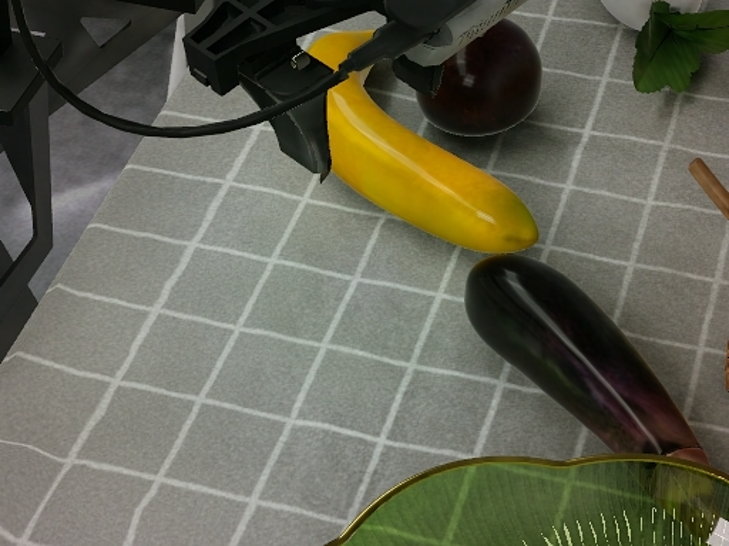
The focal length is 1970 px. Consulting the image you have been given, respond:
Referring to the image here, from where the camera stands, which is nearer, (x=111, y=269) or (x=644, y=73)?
(x=111, y=269)

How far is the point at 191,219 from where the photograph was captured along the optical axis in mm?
910

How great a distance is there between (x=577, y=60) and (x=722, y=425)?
0.897 ft

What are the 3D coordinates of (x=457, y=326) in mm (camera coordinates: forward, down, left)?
(858, 23, -41)

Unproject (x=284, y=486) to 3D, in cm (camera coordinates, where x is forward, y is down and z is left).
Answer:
(78.0, 8.5, 3.2)

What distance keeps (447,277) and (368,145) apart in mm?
75

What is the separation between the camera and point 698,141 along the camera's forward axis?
38.08 inches

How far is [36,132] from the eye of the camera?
3.576 feet

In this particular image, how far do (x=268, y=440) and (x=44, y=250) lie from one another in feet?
1.333

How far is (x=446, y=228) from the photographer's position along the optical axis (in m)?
0.888

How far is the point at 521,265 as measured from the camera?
821mm

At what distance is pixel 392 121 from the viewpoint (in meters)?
0.917

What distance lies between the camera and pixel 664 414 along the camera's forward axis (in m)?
0.771

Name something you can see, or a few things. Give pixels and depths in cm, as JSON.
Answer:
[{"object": "yellow banana", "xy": [430, 195], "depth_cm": 88.7}, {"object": "purple eggplant", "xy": [622, 407], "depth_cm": 77.3}]

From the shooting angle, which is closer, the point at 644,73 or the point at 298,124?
the point at 298,124

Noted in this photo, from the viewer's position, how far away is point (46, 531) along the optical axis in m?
0.759

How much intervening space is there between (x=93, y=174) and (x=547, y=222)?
4.331 feet
